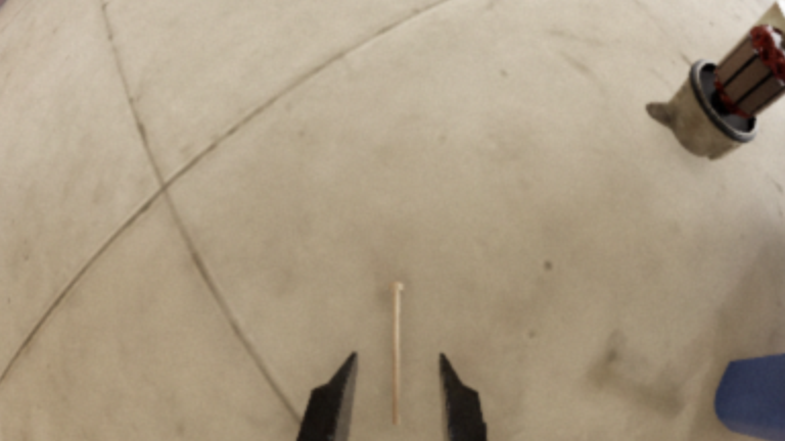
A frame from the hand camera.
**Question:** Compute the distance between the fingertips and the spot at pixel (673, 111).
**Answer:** 225 mm.

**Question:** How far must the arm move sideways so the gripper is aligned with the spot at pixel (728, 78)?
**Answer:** 181 mm to the right.

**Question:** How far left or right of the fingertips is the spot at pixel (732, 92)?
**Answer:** 184 mm to the right.

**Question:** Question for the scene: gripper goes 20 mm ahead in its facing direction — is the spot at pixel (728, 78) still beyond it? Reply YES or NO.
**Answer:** YES.

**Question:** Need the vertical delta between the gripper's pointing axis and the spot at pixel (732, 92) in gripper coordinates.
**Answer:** 130 mm up.

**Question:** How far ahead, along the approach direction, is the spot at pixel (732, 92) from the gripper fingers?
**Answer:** 33 mm.

